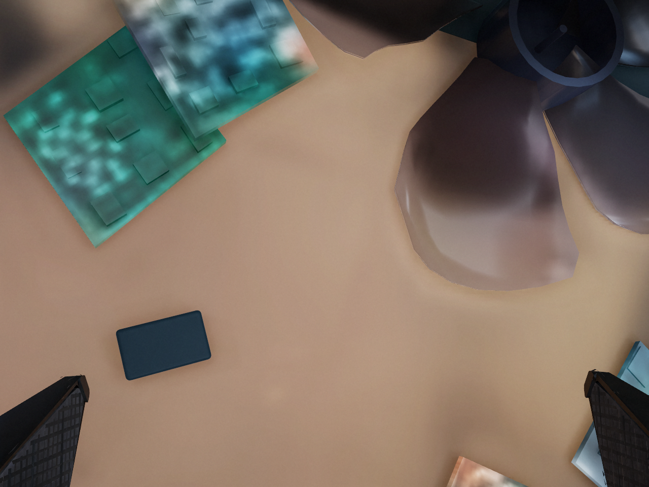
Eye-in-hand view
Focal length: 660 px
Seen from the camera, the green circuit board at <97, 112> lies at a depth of 17 centimeters.
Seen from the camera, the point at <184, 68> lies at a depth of 17 centimeters.
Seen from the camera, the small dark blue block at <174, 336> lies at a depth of 16 centimeters.
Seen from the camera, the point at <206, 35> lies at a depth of 17 centimeters.
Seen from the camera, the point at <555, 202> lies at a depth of 18 centimeters.
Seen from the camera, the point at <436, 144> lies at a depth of 18 centimeters.
